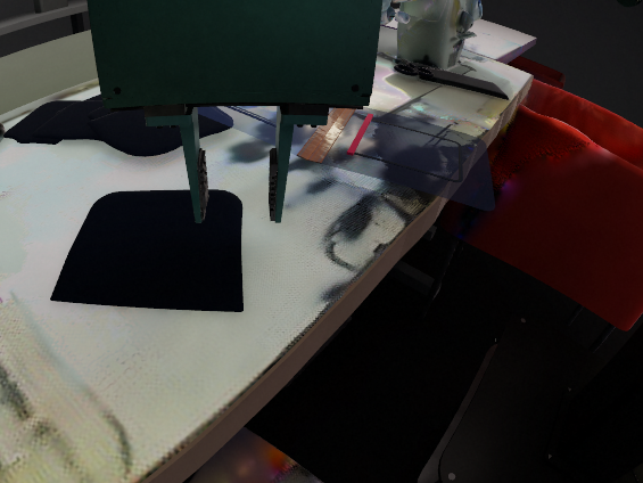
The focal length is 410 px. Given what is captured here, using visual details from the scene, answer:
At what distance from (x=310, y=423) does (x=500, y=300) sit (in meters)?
0.85

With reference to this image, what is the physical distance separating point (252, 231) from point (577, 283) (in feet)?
2.98

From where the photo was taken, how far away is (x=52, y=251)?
0.26 meters

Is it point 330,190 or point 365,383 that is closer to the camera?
point 330,190

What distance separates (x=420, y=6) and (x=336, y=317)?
26.83 inches

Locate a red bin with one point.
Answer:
[568,190]

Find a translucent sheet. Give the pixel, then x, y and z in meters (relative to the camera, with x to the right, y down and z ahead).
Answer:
(386, 144), at (0.076, -0.109, 0.451)

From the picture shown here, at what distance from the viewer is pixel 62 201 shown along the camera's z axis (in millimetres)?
309

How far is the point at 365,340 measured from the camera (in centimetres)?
119.9

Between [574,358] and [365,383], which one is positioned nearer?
[574,358]

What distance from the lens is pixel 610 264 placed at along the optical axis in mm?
807

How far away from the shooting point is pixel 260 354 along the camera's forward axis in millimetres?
224

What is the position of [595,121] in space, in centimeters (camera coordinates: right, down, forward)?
(85.9, -35.7, 102.9)

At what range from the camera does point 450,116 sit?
562 mm

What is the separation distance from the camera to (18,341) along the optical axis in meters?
0.20

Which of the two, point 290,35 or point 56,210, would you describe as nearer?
point 290,35

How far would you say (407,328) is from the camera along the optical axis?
1.25 meters

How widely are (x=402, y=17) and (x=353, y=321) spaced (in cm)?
92.5

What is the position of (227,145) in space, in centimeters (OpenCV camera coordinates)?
(-9.7, -10.2, 41.2)

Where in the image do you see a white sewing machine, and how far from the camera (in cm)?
(433, 24), 70.9 cm
